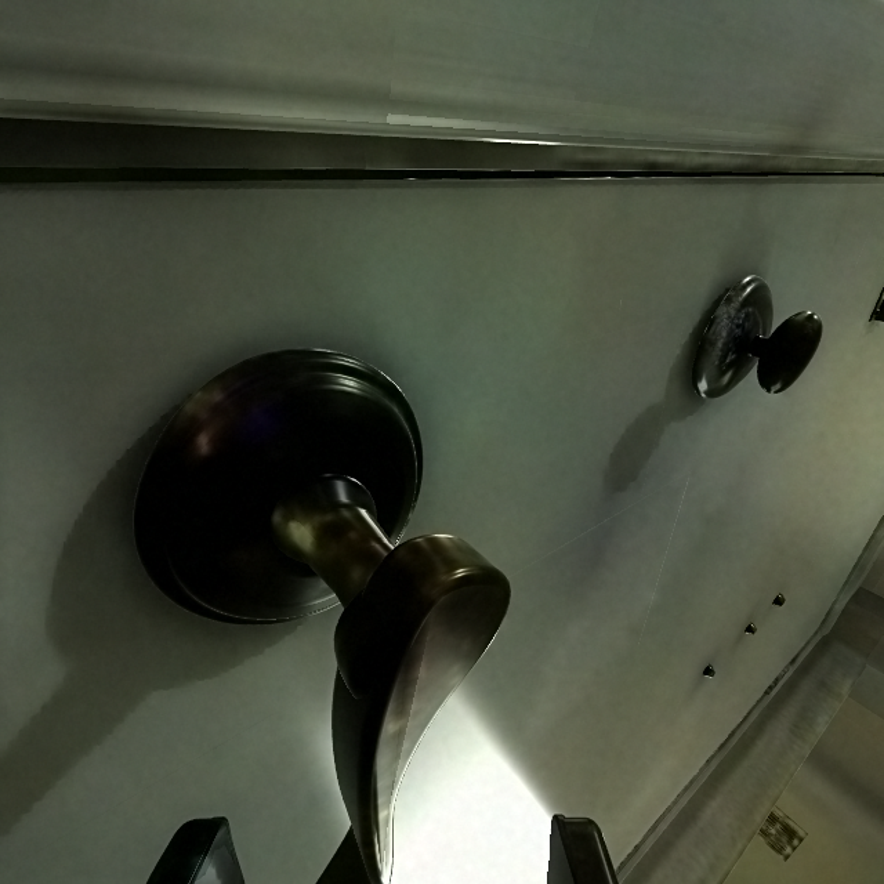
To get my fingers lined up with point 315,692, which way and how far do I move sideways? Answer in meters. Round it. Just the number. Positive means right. -0.03
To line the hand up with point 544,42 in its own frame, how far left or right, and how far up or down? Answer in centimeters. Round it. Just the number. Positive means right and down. +3, -14
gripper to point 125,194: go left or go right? left
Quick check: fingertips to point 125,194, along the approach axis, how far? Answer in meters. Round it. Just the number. 0.02
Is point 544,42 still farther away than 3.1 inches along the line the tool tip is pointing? no
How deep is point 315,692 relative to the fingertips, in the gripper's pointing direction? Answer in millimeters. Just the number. 56
